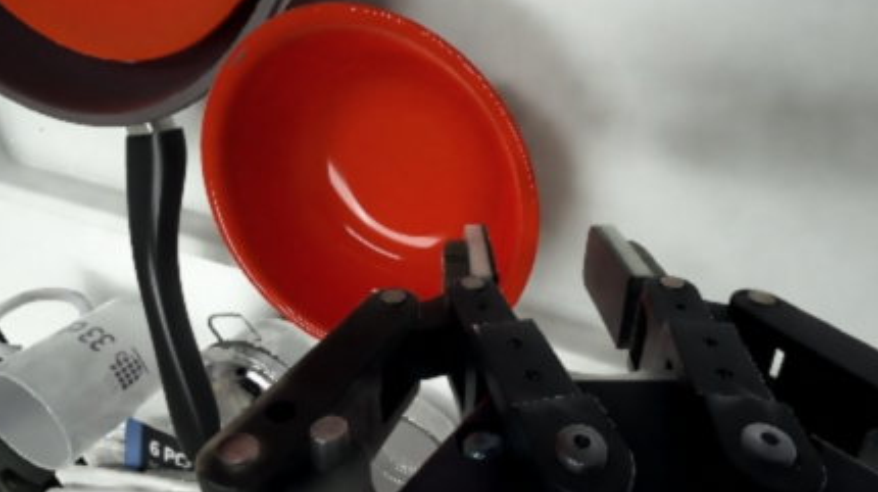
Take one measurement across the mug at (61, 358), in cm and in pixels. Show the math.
True size ≈ 11.9 cm
Edge pixels: (12, 296), (116, 426)
Apparent size = √((116 - 12)² + (426 - 296)²) = 166 px
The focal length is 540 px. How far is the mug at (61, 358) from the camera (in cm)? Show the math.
Distance from the camera = focal length · true size / apparent size = 540 · 11.9 / 166 = 38.7 cm
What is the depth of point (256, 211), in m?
0.278
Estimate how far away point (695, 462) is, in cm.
8.1
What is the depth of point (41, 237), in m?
0.425
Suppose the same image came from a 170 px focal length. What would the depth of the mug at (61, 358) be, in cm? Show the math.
Distance from the camera = focal length · true size / apparent size = 170 · 11.9 / 166 = 12.2 cm
